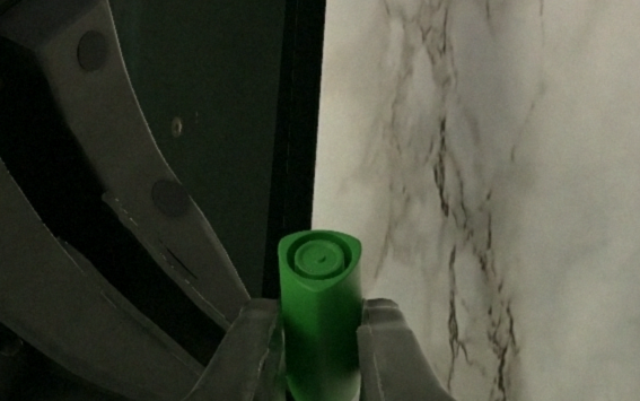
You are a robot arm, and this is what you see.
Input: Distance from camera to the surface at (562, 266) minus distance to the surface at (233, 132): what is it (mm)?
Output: About -137 millimeters.
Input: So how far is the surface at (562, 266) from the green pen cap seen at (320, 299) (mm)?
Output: About 145 millimeters.
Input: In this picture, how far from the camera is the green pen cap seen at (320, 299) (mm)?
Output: About 129 millimeters.
